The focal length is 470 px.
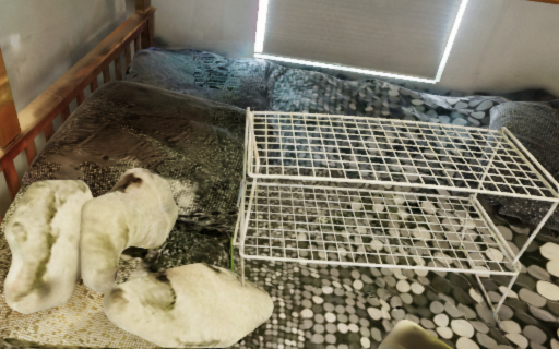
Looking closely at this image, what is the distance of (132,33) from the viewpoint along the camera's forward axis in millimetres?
1784

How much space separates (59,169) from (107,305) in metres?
0.48

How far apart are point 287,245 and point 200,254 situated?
0.702 feet

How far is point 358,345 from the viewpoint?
3.127ft

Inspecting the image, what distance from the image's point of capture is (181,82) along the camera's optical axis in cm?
172.1

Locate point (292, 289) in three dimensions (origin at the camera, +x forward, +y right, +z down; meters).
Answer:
(1.039, 0.025, 0.254)

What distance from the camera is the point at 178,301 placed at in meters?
0.85

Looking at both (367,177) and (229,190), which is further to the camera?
(367,177)

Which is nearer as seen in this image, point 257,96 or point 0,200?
point 0,200

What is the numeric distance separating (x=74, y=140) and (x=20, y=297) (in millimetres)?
466

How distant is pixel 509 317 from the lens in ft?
3.57

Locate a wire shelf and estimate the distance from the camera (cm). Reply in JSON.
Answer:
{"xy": [269, 176], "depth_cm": 80.3}

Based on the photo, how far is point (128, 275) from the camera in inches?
41.21

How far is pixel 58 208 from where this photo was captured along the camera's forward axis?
894 mm

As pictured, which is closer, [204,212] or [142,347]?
[142,347]

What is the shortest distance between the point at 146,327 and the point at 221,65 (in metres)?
1.27

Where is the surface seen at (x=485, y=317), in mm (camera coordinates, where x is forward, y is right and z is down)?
(1106, 463, 326)

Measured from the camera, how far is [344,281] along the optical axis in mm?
1088
